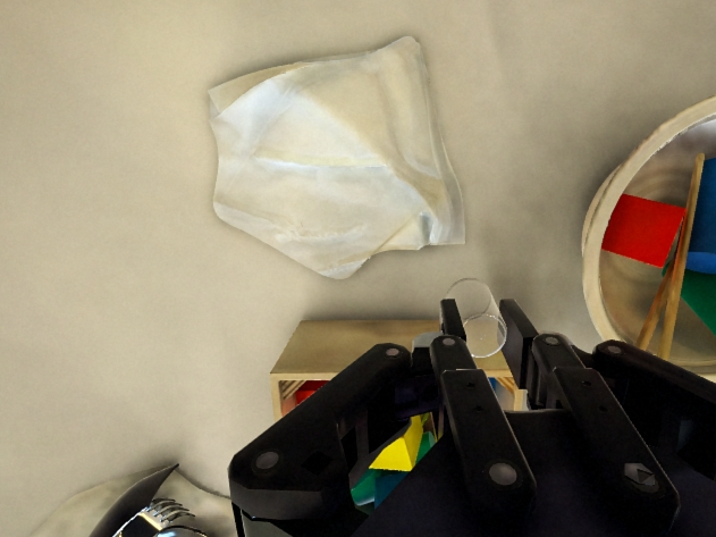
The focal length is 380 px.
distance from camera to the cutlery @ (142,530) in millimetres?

It's 322 mm away.

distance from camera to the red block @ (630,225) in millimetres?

It's 160 mm away.

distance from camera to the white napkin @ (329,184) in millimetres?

It's 225 mm away.

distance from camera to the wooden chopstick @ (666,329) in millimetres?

It's 173 mm away.

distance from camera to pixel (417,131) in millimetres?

It's 210 mm away.

